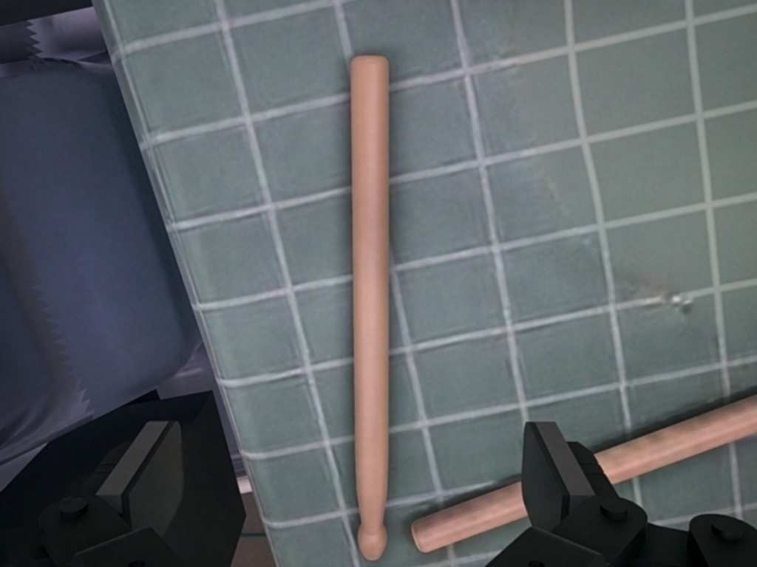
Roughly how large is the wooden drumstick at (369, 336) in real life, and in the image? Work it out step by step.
Physical size ~ 23.2 cm
Endpoints: (369, 55), (369, 560)
Size in pixels = 560 - 55 = 505 px
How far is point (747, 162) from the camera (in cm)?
31.6
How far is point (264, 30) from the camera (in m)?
0.302
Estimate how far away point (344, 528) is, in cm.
36.0
